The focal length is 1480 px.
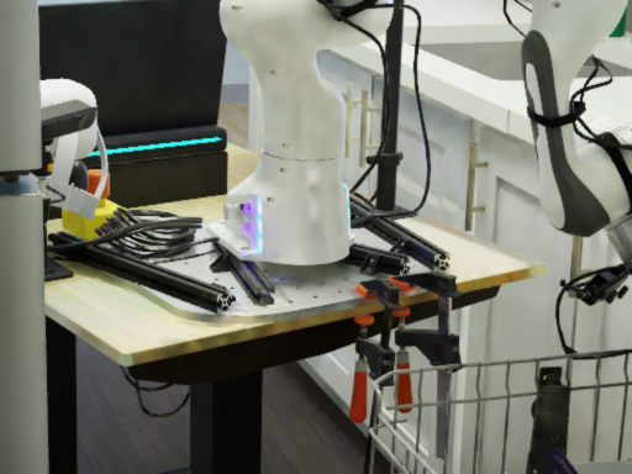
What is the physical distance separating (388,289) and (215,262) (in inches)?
10.80

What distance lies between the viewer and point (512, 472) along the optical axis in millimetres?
2483

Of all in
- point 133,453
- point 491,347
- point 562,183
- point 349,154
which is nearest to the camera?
point 562,183

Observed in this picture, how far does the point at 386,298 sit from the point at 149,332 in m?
0.31

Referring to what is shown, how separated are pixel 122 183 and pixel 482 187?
605 millimetres

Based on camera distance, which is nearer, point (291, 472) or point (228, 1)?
point (228, 1)

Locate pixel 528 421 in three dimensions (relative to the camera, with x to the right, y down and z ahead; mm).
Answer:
(347, 301, 2414)

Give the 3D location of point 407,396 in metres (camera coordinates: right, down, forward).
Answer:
(0.127, 0.221, 2.042)

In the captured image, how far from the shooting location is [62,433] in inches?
97.62

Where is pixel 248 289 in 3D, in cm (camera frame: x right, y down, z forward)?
(-8.9, 6.9, 194.7)

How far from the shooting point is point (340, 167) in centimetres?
200.1

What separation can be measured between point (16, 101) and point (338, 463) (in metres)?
2.32

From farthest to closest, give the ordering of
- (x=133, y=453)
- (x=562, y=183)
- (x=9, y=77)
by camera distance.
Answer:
(x=133, y=453) → (x=562, y=183) → (x=9, y=77)

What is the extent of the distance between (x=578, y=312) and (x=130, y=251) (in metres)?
0.68

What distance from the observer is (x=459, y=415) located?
2.70 metres

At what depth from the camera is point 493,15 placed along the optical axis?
3.36m

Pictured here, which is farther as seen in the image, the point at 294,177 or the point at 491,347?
the point at 491,347

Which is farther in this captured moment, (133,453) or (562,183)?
(133,453)

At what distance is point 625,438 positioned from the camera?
6.947ft

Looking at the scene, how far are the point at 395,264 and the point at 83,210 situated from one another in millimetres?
437

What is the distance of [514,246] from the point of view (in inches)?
95.25

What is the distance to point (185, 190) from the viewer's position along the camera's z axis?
2430mm

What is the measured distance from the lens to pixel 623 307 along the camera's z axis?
2.11 m
